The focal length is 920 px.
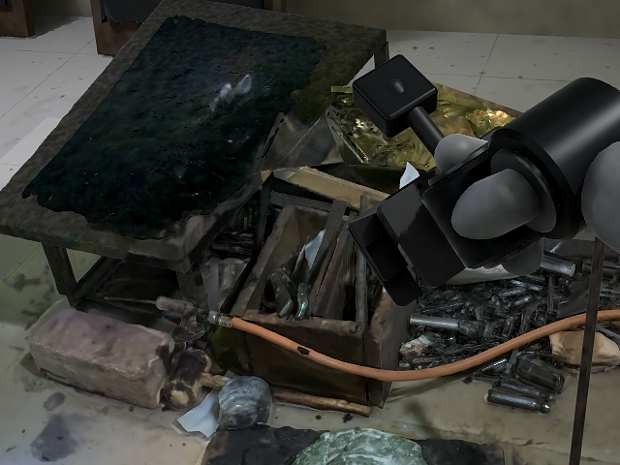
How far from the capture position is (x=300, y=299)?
1431 mm

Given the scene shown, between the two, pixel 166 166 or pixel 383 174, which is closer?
pixel 166 166

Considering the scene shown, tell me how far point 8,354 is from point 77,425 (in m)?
0.256

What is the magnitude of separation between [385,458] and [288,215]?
0.540 meters

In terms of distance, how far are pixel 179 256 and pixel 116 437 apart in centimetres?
31.7

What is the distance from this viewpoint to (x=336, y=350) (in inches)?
55.81

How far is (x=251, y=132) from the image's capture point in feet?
5.622

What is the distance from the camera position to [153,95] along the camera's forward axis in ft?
6.077

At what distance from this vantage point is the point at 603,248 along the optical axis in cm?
103.5

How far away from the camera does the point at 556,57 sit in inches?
95.21

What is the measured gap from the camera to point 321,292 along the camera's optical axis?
4.880 ft

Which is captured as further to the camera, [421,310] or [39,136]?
[39,136]

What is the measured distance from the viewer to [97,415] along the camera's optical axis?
153.2 centimetres

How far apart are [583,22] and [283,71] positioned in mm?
995

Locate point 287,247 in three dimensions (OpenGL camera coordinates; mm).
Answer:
(-41, -27, -1659)

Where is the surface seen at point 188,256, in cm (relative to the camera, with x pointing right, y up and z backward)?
(-19.3, -3.8, -145.0)

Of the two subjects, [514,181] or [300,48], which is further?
[300,48]

